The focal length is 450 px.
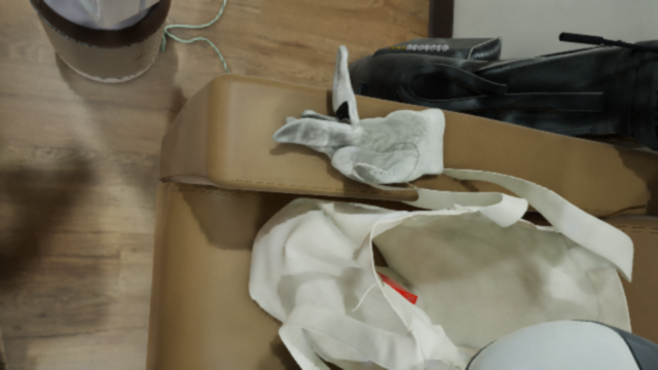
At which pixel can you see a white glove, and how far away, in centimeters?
(394,149), 44.4 centimeters

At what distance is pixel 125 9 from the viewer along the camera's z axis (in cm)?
61.0

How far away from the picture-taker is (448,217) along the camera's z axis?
21.20 inches

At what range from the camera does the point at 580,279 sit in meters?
0.498

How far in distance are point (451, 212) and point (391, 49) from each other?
0.760 meters

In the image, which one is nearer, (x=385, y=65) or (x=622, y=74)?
(x=622, y=74)

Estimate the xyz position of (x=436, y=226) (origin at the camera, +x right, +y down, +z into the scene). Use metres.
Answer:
(0.139, 0.054, 0.585)

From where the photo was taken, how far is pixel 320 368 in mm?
552

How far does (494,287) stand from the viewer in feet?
1.952

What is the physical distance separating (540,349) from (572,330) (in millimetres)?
19

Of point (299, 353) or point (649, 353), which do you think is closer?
point (649, 353)

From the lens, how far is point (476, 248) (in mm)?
574

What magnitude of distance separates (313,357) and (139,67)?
70.6cm

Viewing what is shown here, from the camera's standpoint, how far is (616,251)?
1.413ft

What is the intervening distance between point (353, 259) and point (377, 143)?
11.0 cm

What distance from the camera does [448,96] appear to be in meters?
0.832

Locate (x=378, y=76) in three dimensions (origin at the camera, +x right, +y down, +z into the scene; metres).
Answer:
(0.111, -0.242, 1.011)

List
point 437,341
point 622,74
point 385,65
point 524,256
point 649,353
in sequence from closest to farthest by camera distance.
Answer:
point 649,353 < point 437,341 < point 524,256 < point 622,74 < point 385,65

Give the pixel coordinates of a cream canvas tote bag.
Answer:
[517, 284]
